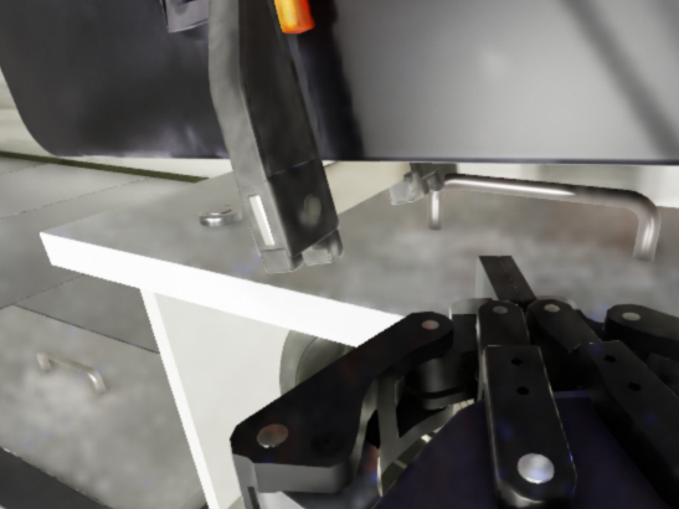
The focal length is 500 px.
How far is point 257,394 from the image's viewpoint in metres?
0.40

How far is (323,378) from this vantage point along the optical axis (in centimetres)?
10.1

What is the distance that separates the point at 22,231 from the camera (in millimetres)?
1121

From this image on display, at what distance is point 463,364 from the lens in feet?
0.38

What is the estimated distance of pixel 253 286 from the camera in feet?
0.70

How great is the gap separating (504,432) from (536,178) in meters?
0.88

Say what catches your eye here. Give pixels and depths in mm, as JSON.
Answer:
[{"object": "clamp", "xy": [286, 225], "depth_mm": 150}, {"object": "cabinet door", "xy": [29, 191], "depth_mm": 1431}]

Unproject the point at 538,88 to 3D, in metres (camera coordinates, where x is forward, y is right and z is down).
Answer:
(0.131, 0.055, -0.045)

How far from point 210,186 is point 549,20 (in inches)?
10.72

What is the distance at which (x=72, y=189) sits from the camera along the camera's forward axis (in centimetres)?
142.5

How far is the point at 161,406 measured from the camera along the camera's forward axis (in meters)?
0.53

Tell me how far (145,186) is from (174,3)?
128.9 cm

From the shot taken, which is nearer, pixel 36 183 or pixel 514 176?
pixel 514 176

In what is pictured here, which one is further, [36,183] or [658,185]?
[36,183]

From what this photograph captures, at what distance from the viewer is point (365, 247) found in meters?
0.23

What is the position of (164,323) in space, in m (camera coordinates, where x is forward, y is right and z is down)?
(0.319, -0.101, 0.044)

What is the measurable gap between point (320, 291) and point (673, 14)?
0.464ft
